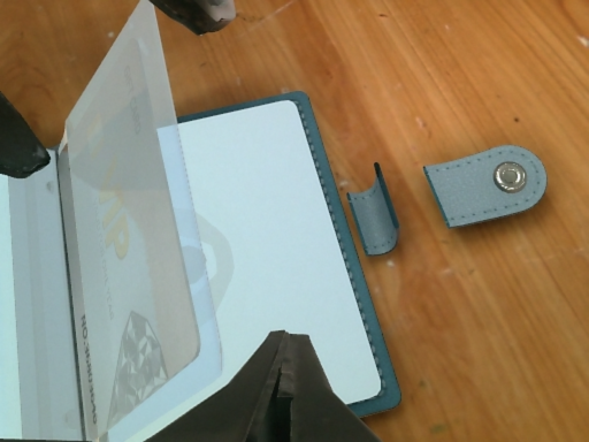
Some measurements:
what's the side-to-side gap from the fingers to the silver card @ (x=74, y=274)
Report lengths in m. Just the number. Positive means right.
=> -0.06
what's the side-to-side gap from the fingers to the spot at (x=330, y=138)
Report lengths in m. Just the number. Count right as positive.
=> 0.01
So is the spot at (x=352, y=172) left of the fingers, or right of them?
=> right
How far in front of the end effector tip, along its axis, is the silver card @ (x=74, y=274) (m)? Just the number.
=> 0.03
